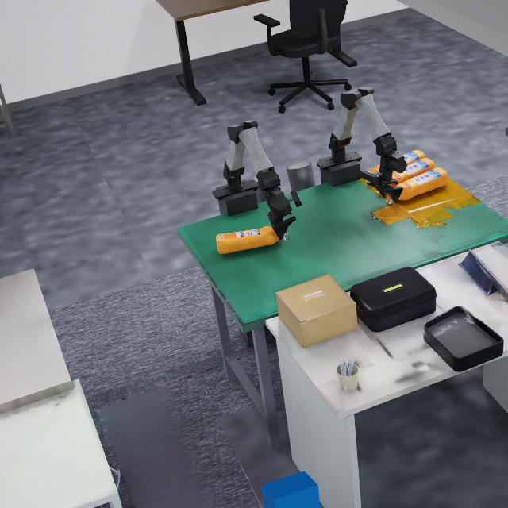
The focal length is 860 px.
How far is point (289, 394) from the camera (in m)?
3.267
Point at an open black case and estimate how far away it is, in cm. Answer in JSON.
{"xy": [461, 326], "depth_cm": 292.4}
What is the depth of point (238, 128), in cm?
340.9
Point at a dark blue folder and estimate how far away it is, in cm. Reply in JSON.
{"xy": [486, 275], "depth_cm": 313.7}
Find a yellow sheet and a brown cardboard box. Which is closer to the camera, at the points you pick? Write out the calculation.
Yellow sheet: at (447, 194), depth ~ 370.6 cm
Brown cardboard box: at (297, 304), depth ~ 300.8 cm
Depths: 300.8 < 370.6
Closer: brown cardboard box
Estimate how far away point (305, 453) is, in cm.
331.2
